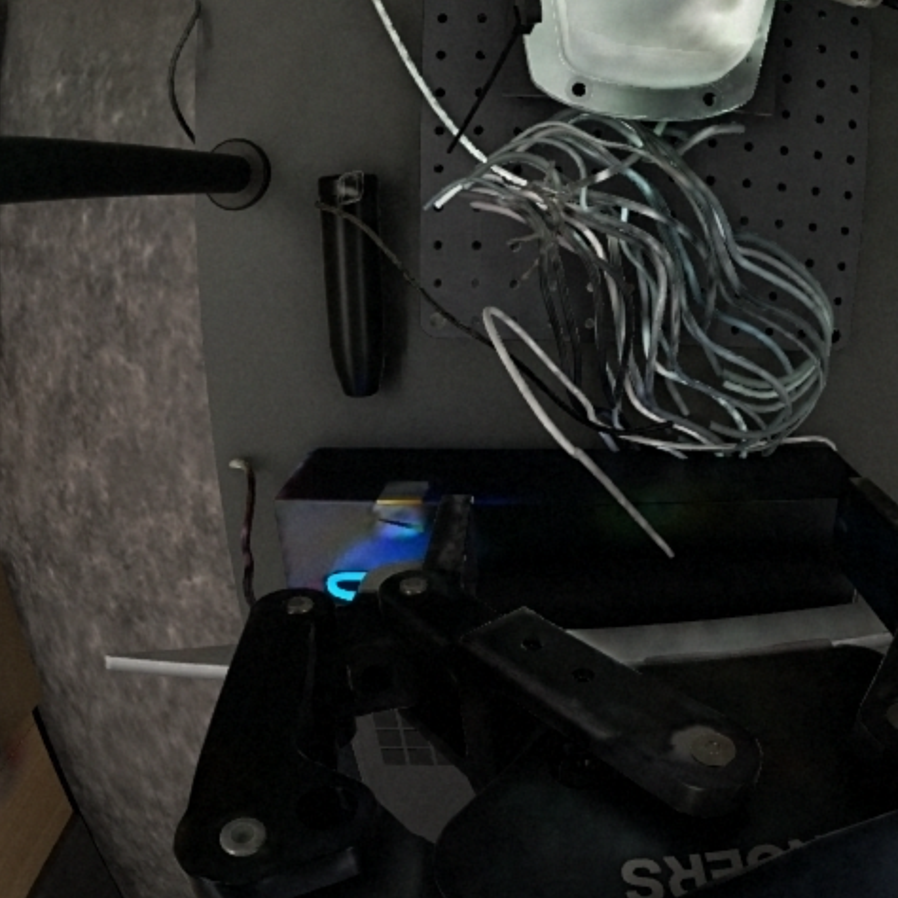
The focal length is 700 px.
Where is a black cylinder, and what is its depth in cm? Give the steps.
Location: (340, 243)
Edge pixels: (326, 304), (382, 300)
Span in the image = √((382 - 326)² + (304 - 300)²) = 56 px
Actual span ≈ 3.7 cm
Distance = focal length · actual span / span in the image = 700 · 3.7 / 56 = 46.2 cm
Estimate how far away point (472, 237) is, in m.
0.449
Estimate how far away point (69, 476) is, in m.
1.516
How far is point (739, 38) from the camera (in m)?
0.322
